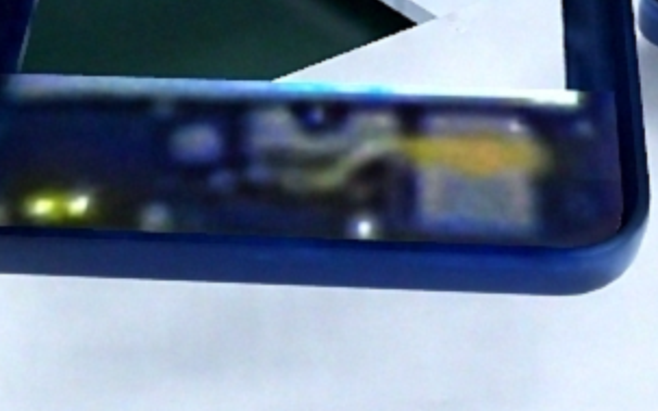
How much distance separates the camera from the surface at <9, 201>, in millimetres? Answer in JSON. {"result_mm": 154}
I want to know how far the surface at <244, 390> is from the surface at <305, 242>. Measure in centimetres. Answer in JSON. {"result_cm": 5.8}
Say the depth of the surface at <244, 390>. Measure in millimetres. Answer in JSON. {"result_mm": 198}
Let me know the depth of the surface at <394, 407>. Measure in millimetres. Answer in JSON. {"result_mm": 197}
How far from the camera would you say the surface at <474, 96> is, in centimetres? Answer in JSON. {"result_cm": 16.2}
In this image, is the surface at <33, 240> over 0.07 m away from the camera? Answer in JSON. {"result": true}
